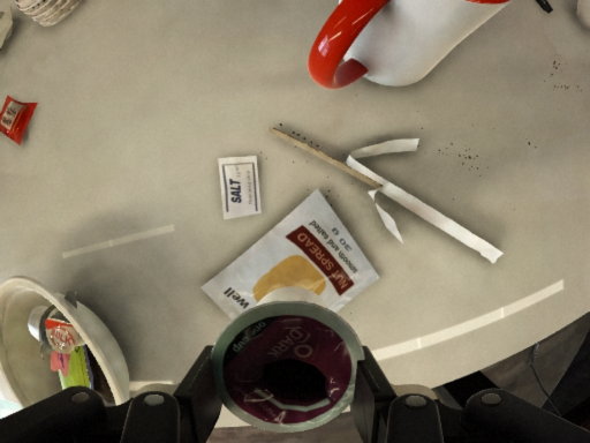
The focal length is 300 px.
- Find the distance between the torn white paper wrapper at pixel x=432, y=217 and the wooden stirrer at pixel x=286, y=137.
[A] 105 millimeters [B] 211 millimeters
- A
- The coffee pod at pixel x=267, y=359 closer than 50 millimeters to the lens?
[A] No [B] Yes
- A
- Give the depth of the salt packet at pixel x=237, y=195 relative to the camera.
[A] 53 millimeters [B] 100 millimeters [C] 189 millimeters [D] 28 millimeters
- C
